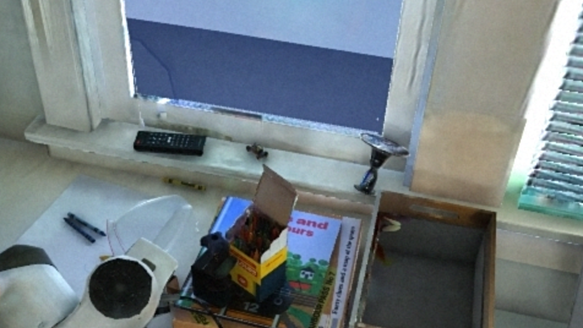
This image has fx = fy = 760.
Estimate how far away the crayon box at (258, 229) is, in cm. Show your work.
Real size ~ 19.7 cm
Opposite edges: (249, 294), (268, 167)
Size in pixels = sqrt((268 - 249)**2 + (294 - 167)**2) = 128 px
Depth = focal length * real size / size in pixels = 760 * 19.7 / 128 = 117.0 cm
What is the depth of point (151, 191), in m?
1.425
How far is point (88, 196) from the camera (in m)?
1.409
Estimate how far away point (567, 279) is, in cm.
139.3
